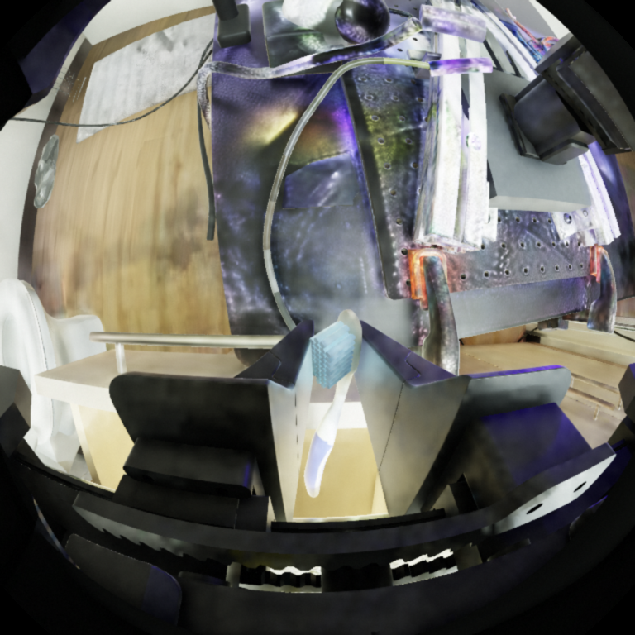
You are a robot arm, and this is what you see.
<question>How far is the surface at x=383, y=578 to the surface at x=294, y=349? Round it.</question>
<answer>About 6 centimetres.</answer>
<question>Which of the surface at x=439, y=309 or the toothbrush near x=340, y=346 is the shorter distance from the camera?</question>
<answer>The toothbrush near x=340, y=346 sits closer.</answer>
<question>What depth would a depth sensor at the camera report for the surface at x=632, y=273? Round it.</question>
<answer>Estimated at 24 centimetres.</answer>
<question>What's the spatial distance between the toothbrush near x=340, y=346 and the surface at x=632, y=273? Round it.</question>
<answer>Looks like 51 centimetres.</answer>
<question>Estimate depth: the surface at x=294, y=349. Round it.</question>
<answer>Depth: 8 centimetres.</answer>
